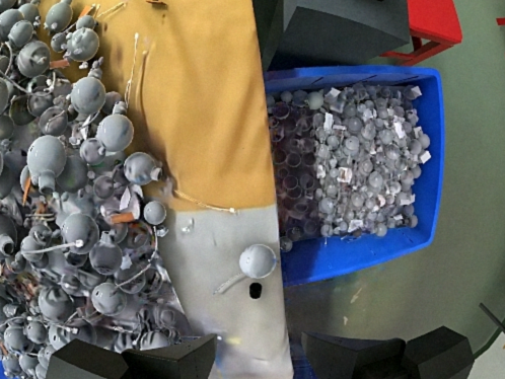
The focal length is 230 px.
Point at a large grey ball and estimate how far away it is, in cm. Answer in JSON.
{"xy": [258, 258], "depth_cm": 20.7}
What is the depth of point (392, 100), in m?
0.405
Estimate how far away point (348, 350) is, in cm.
7.6
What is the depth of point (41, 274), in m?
0.138
